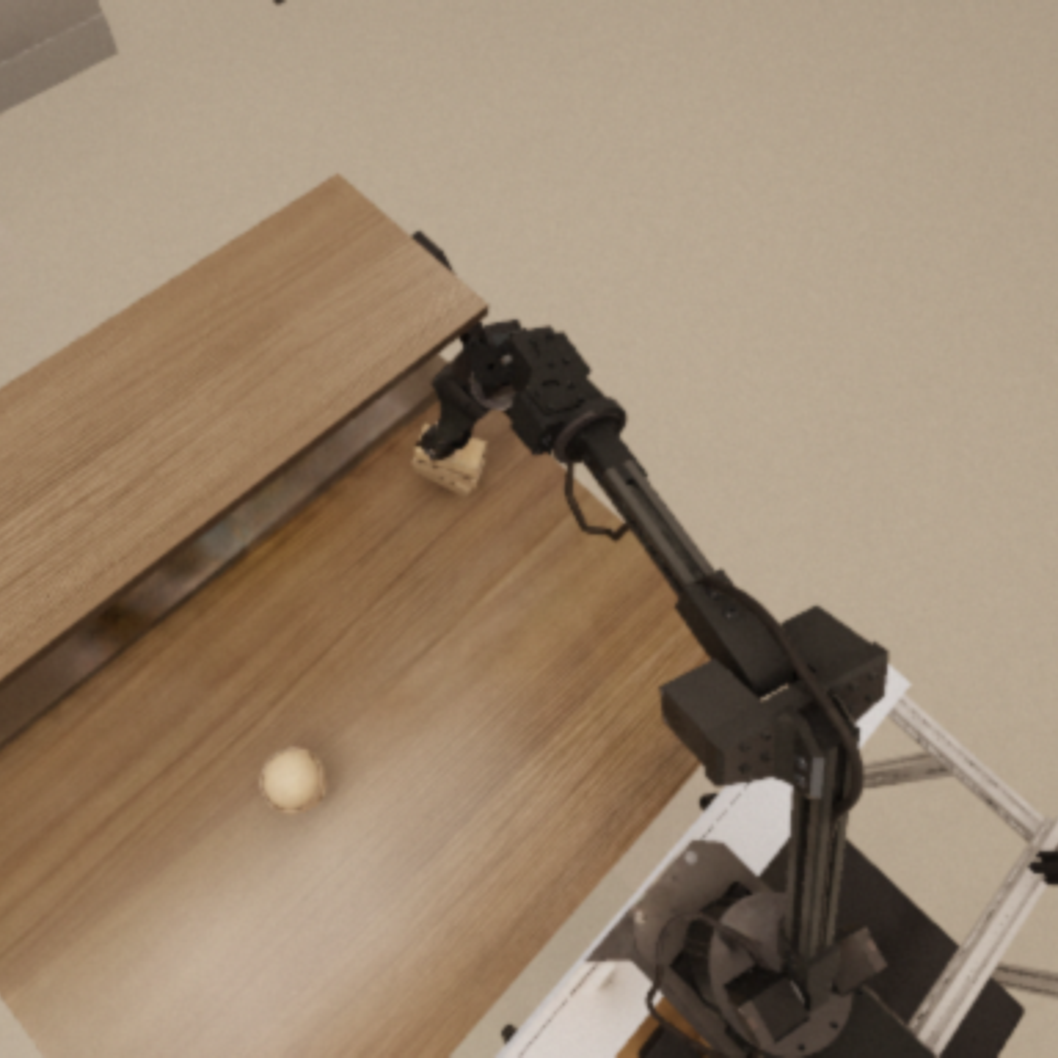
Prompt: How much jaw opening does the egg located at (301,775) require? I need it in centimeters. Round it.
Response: 4 cm

